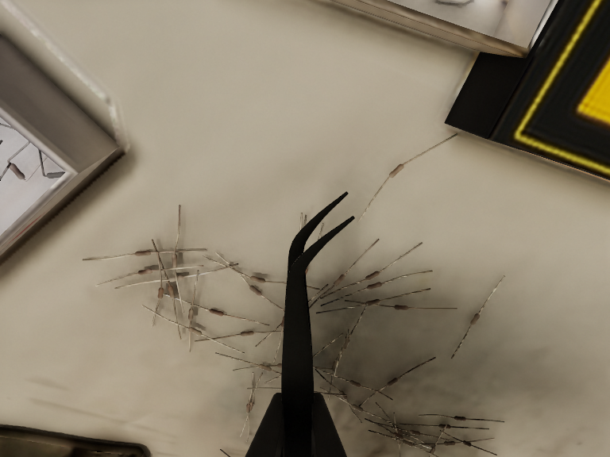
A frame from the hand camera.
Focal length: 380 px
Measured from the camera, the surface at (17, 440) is 22.3 cm away.
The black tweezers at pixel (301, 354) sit 10.3 cm from the camera.
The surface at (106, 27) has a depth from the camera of 13.0 cm.
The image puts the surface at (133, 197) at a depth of 15.9 cm.
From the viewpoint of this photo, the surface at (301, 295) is 9.1 cm away.
